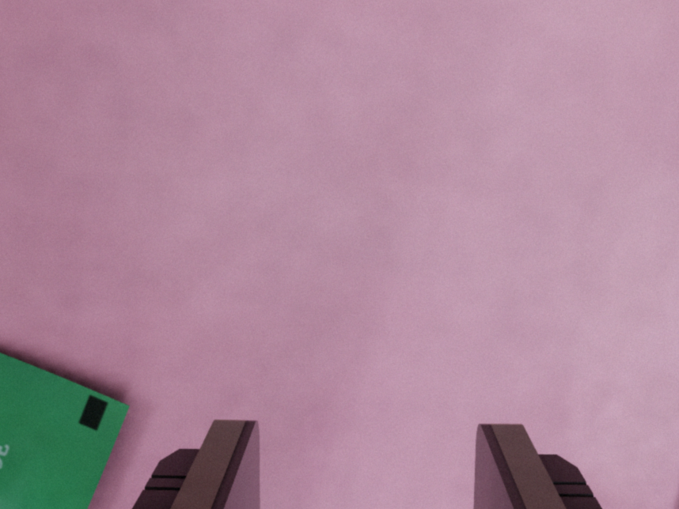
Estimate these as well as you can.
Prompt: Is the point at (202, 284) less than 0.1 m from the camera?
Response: No

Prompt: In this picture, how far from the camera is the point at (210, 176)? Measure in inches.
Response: Roughly 9.0 in

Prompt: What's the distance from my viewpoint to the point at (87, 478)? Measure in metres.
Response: Roughly 0.246 m

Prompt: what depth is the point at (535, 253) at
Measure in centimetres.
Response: Roughly 24.2 cm

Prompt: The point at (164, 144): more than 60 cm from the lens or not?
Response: No

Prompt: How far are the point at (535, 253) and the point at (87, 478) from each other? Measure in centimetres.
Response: Roughly 12.5 cm

